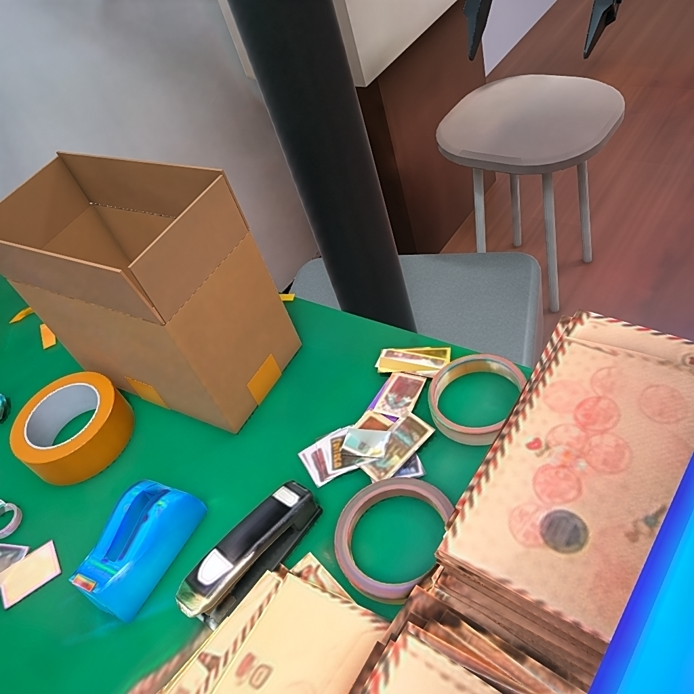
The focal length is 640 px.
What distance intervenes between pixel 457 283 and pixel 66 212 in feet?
2.902

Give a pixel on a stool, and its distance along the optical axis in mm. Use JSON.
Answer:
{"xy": [501, 125], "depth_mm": 1359}

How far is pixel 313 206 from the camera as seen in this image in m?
0.987

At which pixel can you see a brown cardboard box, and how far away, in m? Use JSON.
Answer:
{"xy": [180, 281], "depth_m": 0.508}

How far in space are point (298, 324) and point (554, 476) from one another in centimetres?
38.5

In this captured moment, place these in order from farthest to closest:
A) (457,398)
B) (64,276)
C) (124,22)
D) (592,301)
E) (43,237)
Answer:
1. (592,301)
2. (124,22)
3. (43,237)
4. (457,398)
5. (64,276)

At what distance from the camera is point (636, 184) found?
184.3 centimetres

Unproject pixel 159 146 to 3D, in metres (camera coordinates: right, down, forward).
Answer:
(-0.419, -0.449, 1.424)

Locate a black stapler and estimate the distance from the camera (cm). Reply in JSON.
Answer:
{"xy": [276, 520], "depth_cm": 49.4}

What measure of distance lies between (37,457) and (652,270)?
1488mm

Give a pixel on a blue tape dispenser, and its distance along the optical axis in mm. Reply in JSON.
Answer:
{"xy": [173, 514], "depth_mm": 526}

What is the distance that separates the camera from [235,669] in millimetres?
450

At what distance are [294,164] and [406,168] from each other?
70.7 centimetres

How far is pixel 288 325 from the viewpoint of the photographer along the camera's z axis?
0.643 metres

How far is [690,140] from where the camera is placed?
1.917m

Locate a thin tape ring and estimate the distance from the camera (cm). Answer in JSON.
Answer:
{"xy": [429, 497], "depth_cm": 50.1}

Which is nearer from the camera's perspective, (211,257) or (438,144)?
(211,257)

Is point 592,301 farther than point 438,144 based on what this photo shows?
Yes

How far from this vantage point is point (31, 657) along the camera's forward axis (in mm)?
513

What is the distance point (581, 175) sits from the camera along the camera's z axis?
1.487 m

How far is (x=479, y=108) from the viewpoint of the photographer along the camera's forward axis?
1431 millimetres

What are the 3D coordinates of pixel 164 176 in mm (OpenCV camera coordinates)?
(-162, -151, 566)
